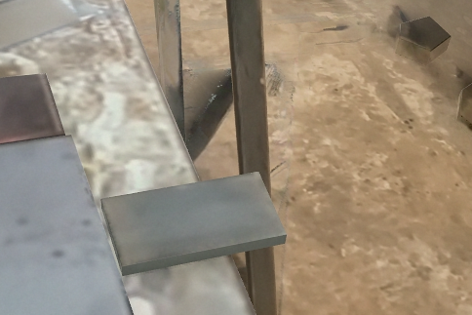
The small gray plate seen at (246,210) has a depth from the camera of 23.5cm.
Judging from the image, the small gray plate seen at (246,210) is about 5.5cm long.
